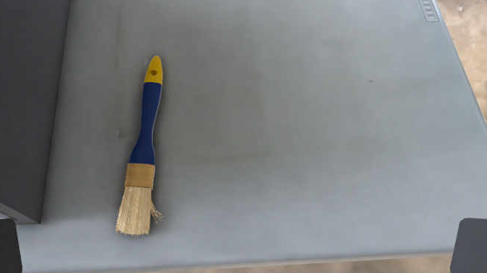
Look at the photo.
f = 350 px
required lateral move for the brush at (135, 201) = left
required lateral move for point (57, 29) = left
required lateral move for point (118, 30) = left
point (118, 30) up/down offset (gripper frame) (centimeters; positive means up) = 8
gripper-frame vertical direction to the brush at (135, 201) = down
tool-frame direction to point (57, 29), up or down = up
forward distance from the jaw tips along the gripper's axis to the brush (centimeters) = 23
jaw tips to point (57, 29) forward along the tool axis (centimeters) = 34
